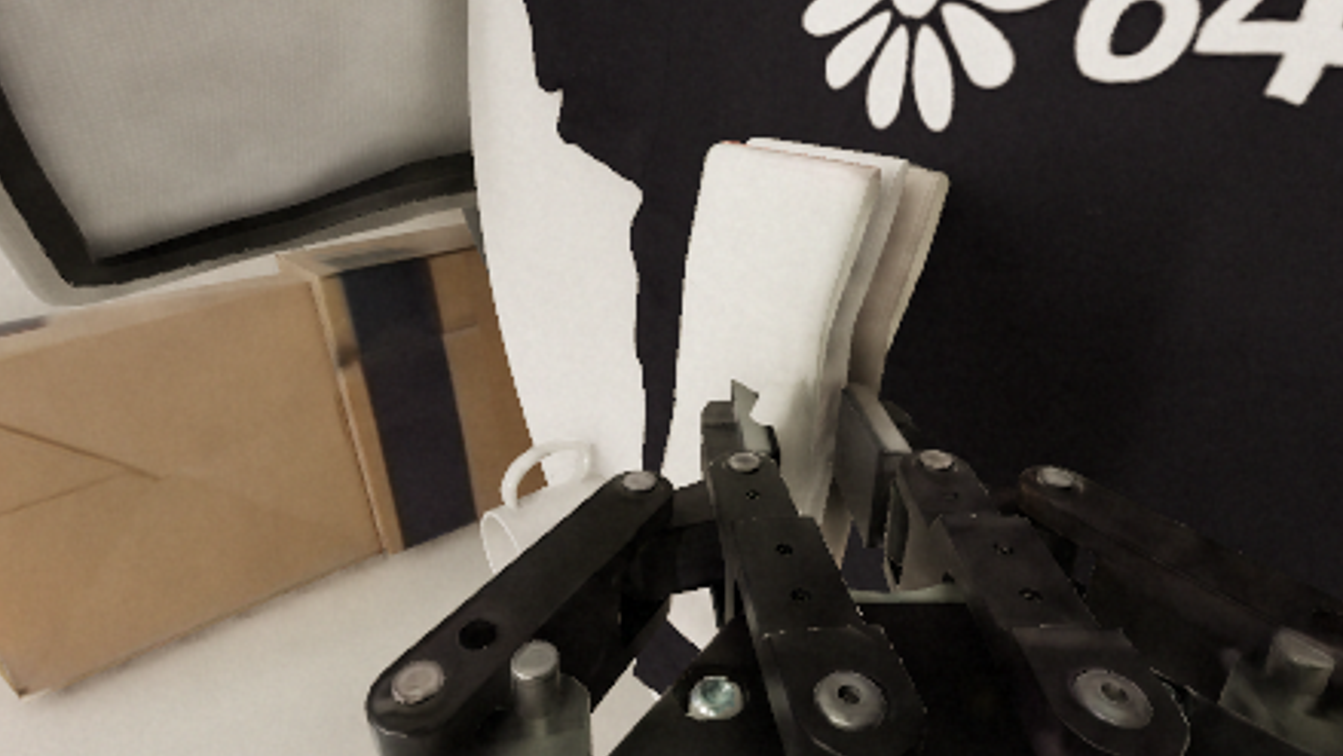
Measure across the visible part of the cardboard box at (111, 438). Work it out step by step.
True size ≈ 55.5 cm
Endpoints: (58, 312), (193, 633)
Size in the image = √((193 − 58)² + (633 − 312)²) = 348 px
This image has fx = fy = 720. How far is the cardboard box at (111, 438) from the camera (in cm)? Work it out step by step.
Distance from the camera = focal length × true size ÷ size in the image = 720 × 55.5 ÷ 348 = 114.8 cm
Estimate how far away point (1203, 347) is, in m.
0.233
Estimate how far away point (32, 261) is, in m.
0.468
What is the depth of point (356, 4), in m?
0.526
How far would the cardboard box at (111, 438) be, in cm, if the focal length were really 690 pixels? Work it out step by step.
Distance from the camera = focal length × true size ÷ size in the image = 690 × 55.5 ÷ 348 = 110.0 cm
